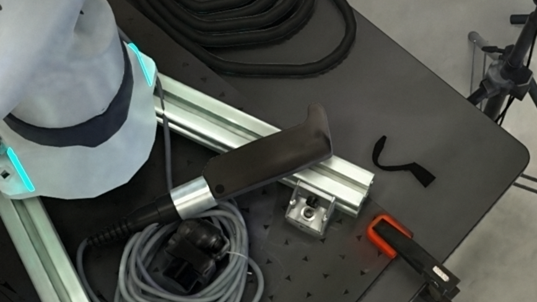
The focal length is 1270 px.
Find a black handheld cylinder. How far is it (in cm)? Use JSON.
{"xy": [237, 163], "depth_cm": 119.8}
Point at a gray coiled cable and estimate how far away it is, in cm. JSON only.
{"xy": [134, 256], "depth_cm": 118.6}
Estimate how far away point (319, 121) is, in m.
1.21
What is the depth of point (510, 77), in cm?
162.9
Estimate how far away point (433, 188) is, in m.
1.29
